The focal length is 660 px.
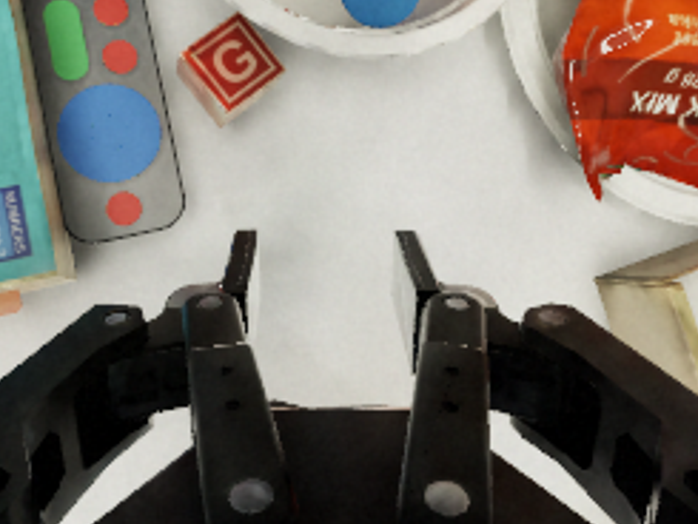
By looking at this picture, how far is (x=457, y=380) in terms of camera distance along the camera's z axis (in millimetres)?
113

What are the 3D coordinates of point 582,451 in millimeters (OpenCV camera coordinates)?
(45, 36, 138)

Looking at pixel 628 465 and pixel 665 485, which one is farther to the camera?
pixel 628 465

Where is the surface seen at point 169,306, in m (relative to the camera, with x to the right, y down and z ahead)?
(-0.041, 0.009, 0.148)

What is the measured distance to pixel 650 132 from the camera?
0.992ft

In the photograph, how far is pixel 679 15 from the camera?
266 mm

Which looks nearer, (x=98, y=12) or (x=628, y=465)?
(x=628, y=465)

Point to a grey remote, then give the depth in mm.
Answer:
[92,9], 245 mm

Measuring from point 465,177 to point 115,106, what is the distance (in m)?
0.156

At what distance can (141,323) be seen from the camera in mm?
132

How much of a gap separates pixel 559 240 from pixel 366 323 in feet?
0.334

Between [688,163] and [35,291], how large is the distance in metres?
0.289

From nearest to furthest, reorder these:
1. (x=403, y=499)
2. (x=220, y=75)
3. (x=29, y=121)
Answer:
(x=403, y=499)
(x=29, y=121)
(x=220, y=75)

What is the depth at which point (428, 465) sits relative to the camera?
3.78 inches

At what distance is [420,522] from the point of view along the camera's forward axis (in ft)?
0.289

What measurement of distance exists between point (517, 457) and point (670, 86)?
175 mm

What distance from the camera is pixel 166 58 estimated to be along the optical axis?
262 mm

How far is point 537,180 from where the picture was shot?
0.313 meters
